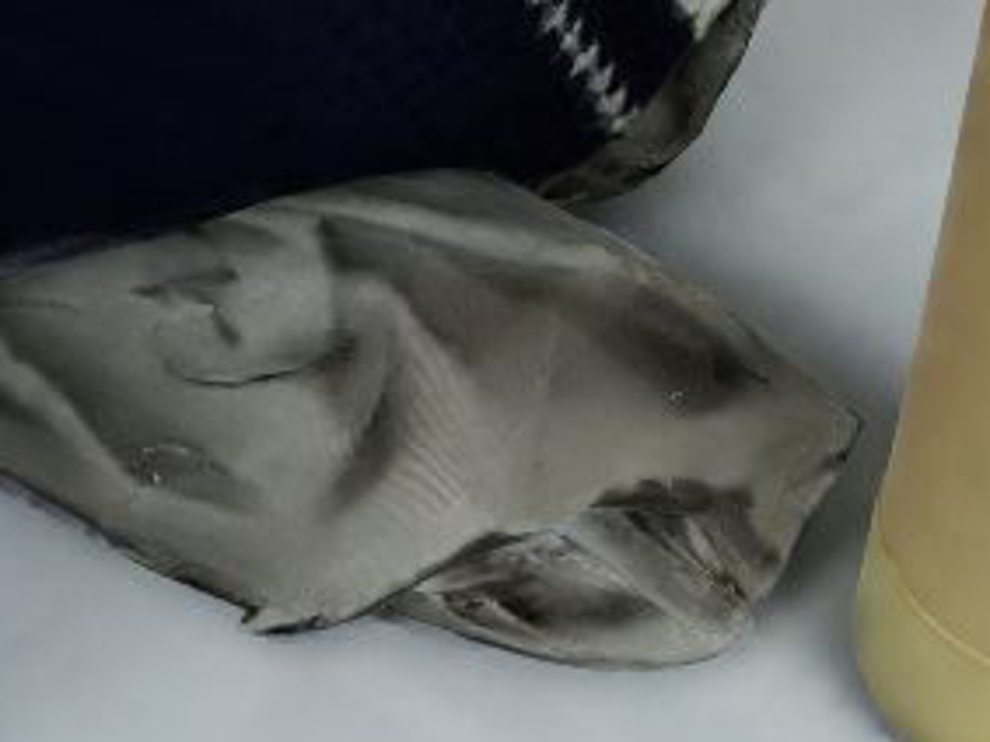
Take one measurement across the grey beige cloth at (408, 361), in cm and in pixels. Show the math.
Physical size ≈ 10.9 cm
Edges: (343, 182), (516, 654)
Size in the image = sqrt((516 - 343)^2 + (654 - 182)^2) = 503 px
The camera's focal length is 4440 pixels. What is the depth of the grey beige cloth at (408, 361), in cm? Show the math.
Distance from the camera = focal length * physical size / size in the image = 4440 * 10.9 / 503 = 96.2 cm
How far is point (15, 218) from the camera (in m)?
0.95
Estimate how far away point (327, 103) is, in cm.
93.6
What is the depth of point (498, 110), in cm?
96.7
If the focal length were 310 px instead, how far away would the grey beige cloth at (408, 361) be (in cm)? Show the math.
Distance from the camera = focal length * physical size / size in the image = 310 * 10.9 / 503 = 6.7 cm
